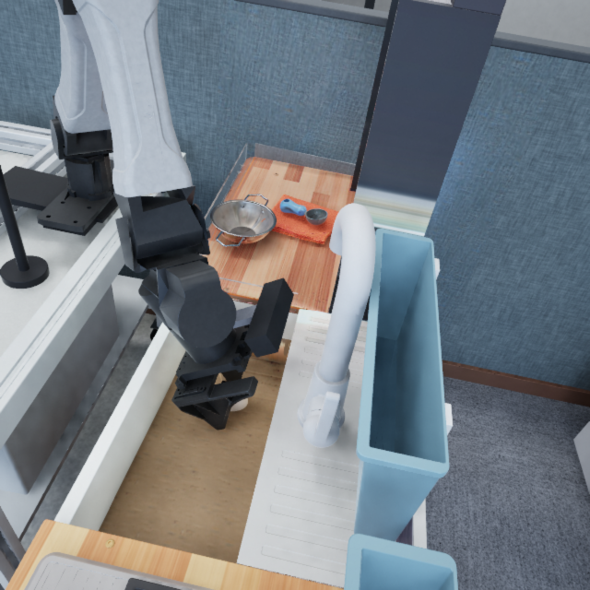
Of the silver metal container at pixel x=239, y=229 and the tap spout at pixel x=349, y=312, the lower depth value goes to the tap spout.
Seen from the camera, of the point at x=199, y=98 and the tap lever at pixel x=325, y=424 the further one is the point at x=199, y=98.
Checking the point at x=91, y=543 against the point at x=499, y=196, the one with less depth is the point at x=91, y=543.
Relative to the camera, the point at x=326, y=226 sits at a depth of 31.1 inches.
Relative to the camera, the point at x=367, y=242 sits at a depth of 15.5 inches.
